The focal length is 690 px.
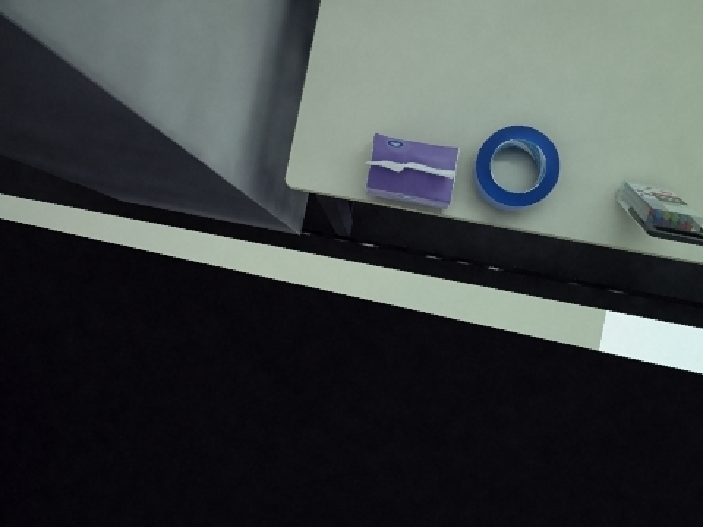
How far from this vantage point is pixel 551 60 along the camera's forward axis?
3.509 feet

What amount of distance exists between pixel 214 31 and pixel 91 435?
1.356m

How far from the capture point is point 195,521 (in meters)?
1.818

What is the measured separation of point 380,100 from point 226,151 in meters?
0.256

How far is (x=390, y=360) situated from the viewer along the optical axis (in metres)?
1.820

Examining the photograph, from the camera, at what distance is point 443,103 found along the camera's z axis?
1073mm

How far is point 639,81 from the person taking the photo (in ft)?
3.486

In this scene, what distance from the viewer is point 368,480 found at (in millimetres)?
1806

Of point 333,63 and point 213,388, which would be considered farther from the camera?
point 213,388

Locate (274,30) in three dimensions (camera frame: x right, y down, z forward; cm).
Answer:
(-12.9, -39.1, 115.2)

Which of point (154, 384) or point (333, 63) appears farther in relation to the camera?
point (154, 384)

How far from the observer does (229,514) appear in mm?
1815

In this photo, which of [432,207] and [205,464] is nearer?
[432,207]

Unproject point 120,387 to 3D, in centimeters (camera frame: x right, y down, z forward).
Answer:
(-62.6, 33.6, 184.6)

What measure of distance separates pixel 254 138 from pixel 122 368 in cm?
97.2

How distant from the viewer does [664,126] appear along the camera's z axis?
1057 mm

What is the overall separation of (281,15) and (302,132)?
249 millimetres

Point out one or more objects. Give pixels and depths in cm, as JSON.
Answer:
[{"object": "purple tissue pack", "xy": [423, 176], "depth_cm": 99.8}, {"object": "marker pen case", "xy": [643, 201], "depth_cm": 93.8}, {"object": "blue tape roll", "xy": [494, 196], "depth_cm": 101.4}]
